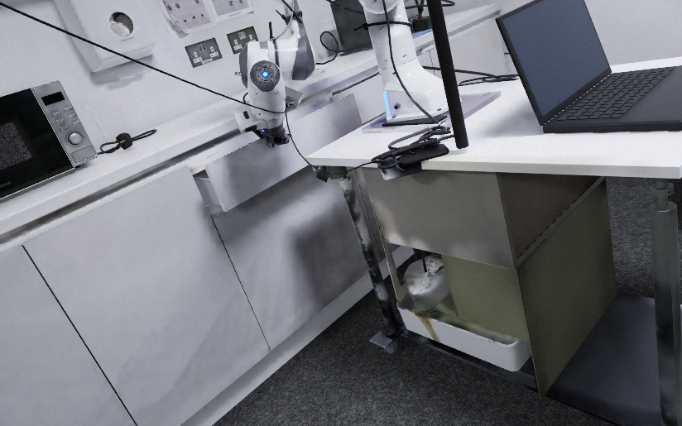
**Out of the cupboard door at [110, 268] and the laptop at [665, 102], which one is the farther away?
Options: the cupboard door | the laptop**
the cupboard door

**Distance of the socket at [189, 50] from the lens?
Options: 1.9 m | 1.2 m | 3.0 m**
1.9 m

**Of the two, the microwave at [42, 131] and the spot at pixel [502, 247], which is closest to the camera?
Options: the microwave at [42, 131] | the spot at pixel [502, 247]**
the spot at pixel [502, 247]

**Taking depth into account, what's the distance between the laptop at [665, 102] and the spot at pixel [536, 292]?
Options: 2.6 m | 1.5 m | 0.9 m | 0.5 m**
0.5 m

**Judging by depth only, is the spot at pixel [598, 409] nearer to the viewer than the spot at pixel [390, 296]?
Options: No | Yes**
Yes

**Based on this photo, what's the distance between the cupboard door at [110, 268] and the socket at [189, 50]?
Options: 2.2 m | 1.1 m**
1.1 m

**How far away from the viewer does the spot at pixel [658, 250] sit?
Options: 2.2 m | 1.1 m | 1.6 m | 0.8 m**
0.8 m

**What depth would a depth sensor at the camera report for the spot at pixel [536, 292]?
Options: 2.0 m | 1.1 m**
1.1 m

